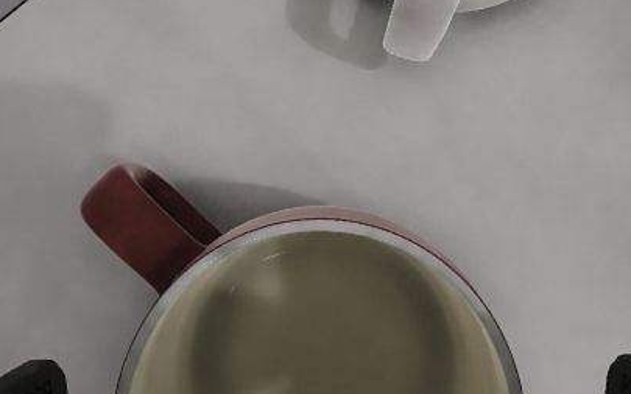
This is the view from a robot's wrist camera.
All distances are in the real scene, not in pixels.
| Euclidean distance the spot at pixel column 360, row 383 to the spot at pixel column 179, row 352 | 0.058 metres. |
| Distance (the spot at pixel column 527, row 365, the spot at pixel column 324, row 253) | 0.076 metres. |
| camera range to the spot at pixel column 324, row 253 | 0.206 metres. |
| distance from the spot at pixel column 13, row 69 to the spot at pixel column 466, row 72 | 0.159 metres. |
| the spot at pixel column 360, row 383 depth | 0.202 metres. |
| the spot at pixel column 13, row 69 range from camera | 0.220 metres. |
